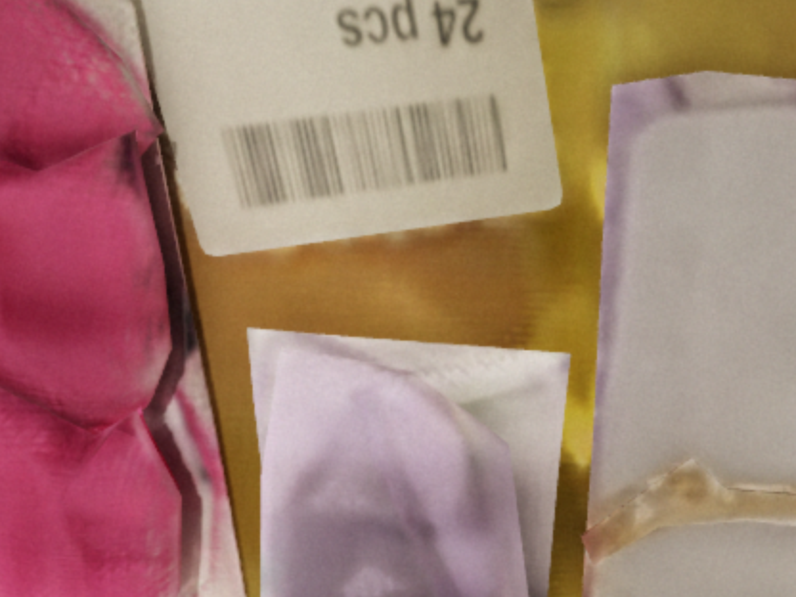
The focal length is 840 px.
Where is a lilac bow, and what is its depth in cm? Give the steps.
Position in the image: (391, 567)
Opposite edges: (260, 557), (548, 580)
Span in pixels = √((548 − 260)² + (580 − 557)²) = 289 px
True span ≈ 3.5 cm
Depth = focal length × true span / span in pixels = 840 × 3.5 / 289 = 10.2 cm
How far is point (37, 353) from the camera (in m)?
0.103
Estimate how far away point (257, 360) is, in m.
0.102
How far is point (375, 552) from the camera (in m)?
0.095
